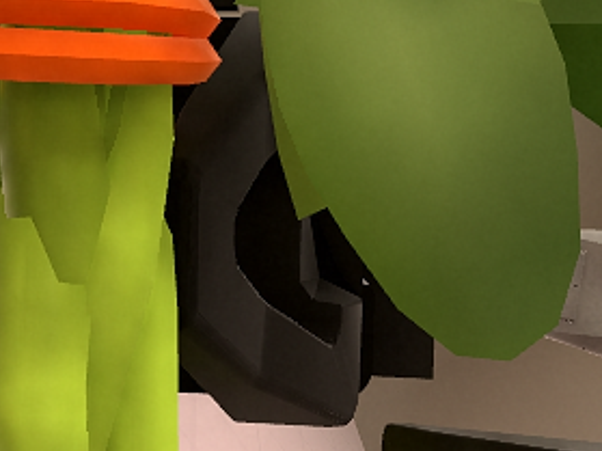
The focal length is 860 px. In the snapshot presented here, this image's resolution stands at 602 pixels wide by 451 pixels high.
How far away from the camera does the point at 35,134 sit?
64 millimetres

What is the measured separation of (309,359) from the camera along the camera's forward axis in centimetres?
12.0

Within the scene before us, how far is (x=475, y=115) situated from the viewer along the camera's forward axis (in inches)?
2.47

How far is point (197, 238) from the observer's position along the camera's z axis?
0.244ft

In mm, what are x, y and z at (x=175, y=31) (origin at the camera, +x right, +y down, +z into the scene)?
(-10, -15, 65)

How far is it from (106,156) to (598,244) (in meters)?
0.673

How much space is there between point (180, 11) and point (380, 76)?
1.6cm

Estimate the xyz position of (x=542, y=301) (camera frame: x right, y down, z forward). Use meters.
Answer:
(0.016, 0.005, 0.060)

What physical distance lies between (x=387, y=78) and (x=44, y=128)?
2.6cm

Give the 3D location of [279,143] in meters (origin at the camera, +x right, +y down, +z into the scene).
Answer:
(-0.002, -0.008, 0.082)

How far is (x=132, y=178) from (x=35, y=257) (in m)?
0.010

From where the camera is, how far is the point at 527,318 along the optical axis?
60mm

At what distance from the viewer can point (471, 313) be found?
0.202ft

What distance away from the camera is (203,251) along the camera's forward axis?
7.6cm

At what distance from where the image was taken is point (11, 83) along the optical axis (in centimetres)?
6.5

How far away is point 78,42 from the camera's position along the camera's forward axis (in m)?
0.058

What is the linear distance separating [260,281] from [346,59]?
2.79 inches
